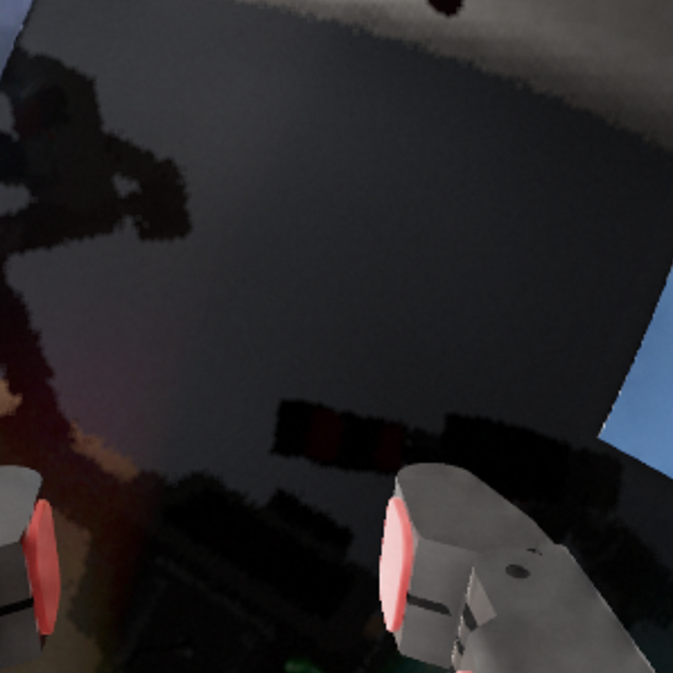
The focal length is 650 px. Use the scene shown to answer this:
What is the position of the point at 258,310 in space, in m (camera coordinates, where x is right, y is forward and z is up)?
(-0.035, 0.292, 0.012)

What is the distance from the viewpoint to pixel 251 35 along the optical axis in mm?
294

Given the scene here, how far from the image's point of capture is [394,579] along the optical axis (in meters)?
0.167

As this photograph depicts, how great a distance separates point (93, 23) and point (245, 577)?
1.010 feet

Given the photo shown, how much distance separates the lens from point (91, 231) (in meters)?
0.316

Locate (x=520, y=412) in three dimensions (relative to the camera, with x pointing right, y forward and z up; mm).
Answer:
(77, 263, -30)

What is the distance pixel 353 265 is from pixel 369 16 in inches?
4.66

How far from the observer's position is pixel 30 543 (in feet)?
0.466

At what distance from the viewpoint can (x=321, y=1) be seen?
0.285 m

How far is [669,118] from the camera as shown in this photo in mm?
246

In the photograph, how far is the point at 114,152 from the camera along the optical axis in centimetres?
31.3

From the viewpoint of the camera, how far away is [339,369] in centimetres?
28.3

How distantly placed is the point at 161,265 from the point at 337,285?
0.291 ft

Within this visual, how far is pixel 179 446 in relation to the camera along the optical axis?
30.2 centimetres

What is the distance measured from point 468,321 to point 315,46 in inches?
5.70

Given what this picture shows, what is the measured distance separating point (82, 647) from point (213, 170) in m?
0.271

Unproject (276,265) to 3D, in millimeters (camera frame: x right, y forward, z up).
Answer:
(-27, 290, 32)
